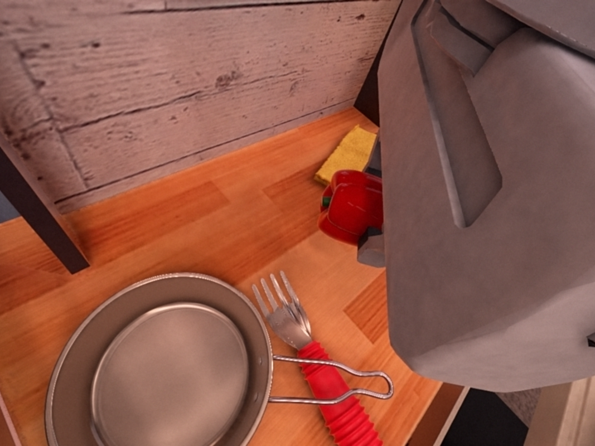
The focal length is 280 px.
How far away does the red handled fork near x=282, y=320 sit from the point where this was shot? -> About 7.8 in.
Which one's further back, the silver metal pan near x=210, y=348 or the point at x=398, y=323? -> The silver metal pan near x=210, y=348, by depth.
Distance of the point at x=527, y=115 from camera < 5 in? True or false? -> true
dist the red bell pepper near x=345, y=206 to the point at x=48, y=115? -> About 6.6 in apart.
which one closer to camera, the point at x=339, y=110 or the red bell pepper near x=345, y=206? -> I'd say the red bell pepper near x=345, y=206.
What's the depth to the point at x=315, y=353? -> The camera is 6.9 in from the point at x=315, y=353.
